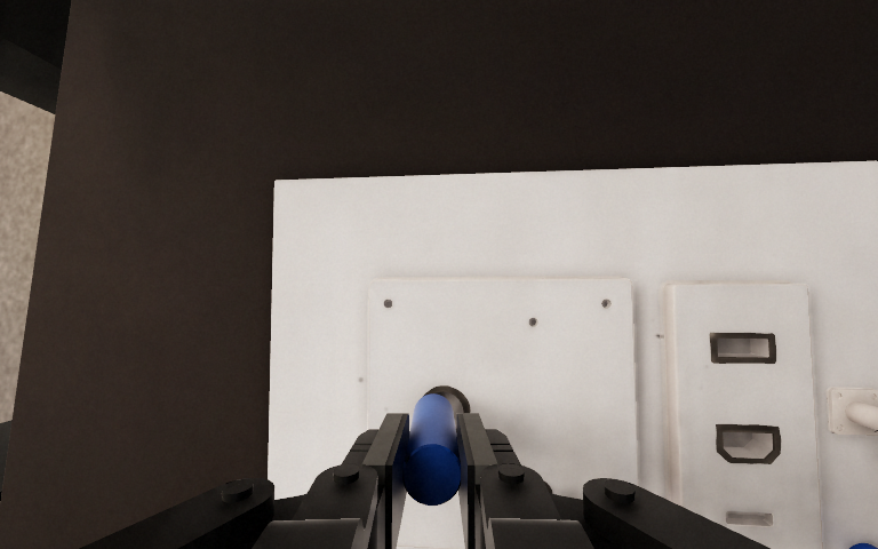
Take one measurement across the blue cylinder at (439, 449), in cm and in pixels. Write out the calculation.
Actual size: about 1.4 cm
Opposite edges: (406, 449), (458, 449)
Apparent size = 458 - 406 = 52 px
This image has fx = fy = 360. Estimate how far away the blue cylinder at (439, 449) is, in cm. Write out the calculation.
Depth = focal length * actual size / apparent size = 360 * 1.4 / 52 = 9.7 cm
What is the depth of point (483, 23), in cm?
17.1
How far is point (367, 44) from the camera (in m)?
0.176
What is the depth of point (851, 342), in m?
0.143
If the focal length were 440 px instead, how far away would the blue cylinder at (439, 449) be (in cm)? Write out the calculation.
Depth = focal length * actual size / apparent size = 440 * 1.4 / 52 = 11.8 cm
